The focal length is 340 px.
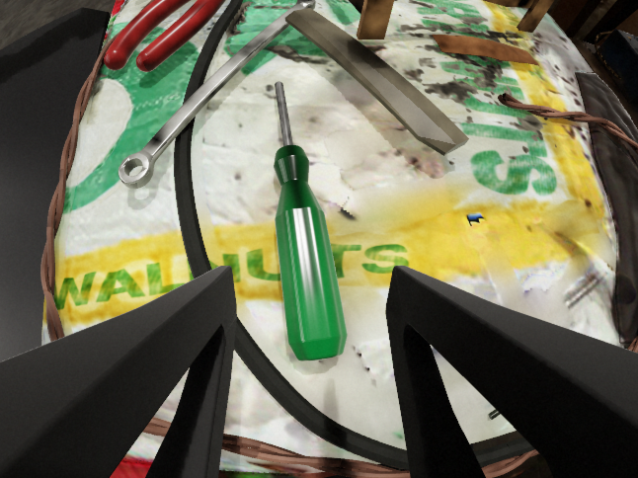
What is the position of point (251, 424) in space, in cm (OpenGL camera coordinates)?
(-3.0, -8.4, -13.4)

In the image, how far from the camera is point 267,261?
0.16 m

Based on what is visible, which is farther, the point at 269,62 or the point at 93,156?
the point at 269,62

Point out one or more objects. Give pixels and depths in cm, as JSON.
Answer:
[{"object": "grey flat file", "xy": [381, 88], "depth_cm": 17.0}, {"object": "silver spanner", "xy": [182, 120], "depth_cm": 16.1}, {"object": "brown twisted wire", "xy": [81, 106], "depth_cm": 17.3}, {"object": "red handled pliers", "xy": [119, 51], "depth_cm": 17.6}, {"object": "black cable", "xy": [387, 454], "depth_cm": 12.5}, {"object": "green handled screwdriver", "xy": [308, 326], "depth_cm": 12.8}]

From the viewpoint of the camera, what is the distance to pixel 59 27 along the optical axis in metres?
0.36

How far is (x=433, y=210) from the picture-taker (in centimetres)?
17.2

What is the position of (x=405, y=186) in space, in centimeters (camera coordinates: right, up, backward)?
(4.7, 2.8, -17.5)

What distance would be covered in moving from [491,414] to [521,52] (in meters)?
0.27

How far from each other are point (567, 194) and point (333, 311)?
0.18m

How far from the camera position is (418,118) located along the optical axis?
16.5 cm

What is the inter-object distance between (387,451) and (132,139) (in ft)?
0.70

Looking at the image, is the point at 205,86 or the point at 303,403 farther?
the point at 205,86

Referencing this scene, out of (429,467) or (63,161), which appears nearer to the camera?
(429,467)

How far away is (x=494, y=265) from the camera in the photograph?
16.5 centimetres

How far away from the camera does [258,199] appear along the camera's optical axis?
0.17m

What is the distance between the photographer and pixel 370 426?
13.7cm

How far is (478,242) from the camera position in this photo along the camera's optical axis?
16.9 centimetres

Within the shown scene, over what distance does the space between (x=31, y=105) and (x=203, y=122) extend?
369mm
